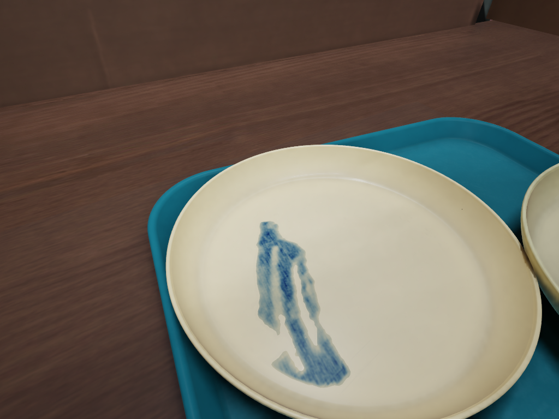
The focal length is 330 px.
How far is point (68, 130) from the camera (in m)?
0.313
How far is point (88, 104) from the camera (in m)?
0.355
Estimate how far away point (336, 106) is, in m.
0.363
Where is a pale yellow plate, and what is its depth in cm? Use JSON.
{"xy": [357, 267], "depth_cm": 18.5}
